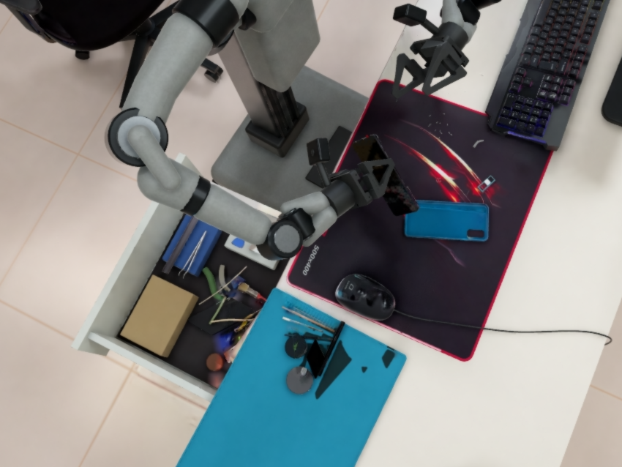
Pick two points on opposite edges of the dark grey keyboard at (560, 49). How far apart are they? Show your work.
Real size ≈ 16.3 cm
Endpoints: (515, 34), (589, 59)
Size in the image = √((589 - 515)² + (59 - 34)²) = 78 px
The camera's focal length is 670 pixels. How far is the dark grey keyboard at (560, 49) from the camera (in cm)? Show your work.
Depth = focal length · real size / size in the image = 670 · 16.3 / 78 = 140.0 cm
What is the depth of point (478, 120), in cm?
142.6
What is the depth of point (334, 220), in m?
1.162
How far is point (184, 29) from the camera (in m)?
1.008
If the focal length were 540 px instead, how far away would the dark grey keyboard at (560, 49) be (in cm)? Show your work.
Depth = focal length · real size / size in the image = 540 · 16.3 / 78 = 112.8 cm
